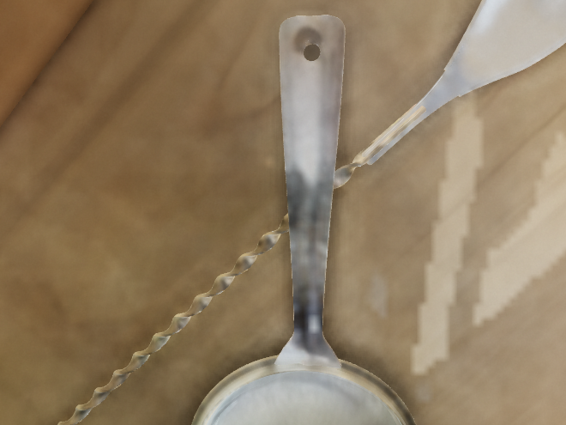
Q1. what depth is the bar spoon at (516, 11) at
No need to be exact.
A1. approx. 7 centimeters

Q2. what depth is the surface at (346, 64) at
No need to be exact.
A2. approx. 8 centimeters

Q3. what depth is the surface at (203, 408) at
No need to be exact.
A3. approx. 8 centimeters

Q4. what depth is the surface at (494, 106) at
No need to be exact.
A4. approx. 7 centimeters

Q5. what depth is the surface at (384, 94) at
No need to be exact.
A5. approx. 8 centimeters

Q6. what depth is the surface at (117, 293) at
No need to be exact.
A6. approx. 9 centimeters

